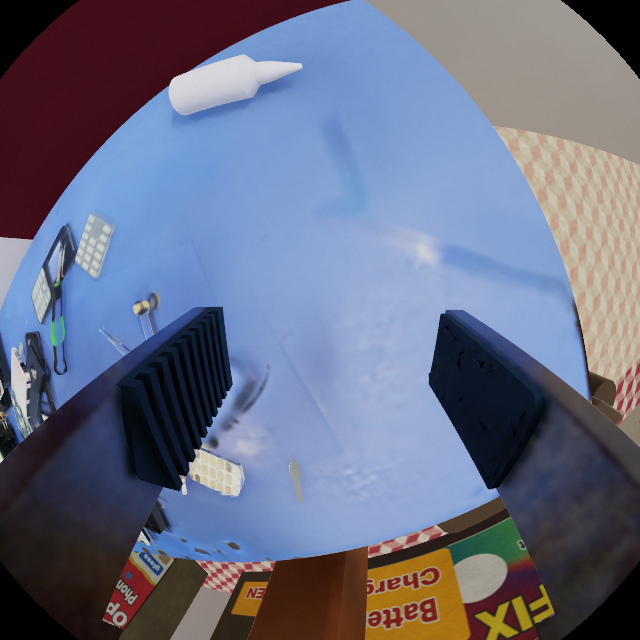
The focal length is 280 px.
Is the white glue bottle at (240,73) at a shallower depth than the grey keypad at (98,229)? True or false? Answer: true
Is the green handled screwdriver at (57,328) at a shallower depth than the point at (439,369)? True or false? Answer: false
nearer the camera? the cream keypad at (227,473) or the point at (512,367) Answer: Pretty sure it's the point at (512,367).
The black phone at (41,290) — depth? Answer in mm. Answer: Approximately 191 mm.
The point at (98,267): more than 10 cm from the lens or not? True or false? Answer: true
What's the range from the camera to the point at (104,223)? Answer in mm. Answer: Depth: 172 mm.
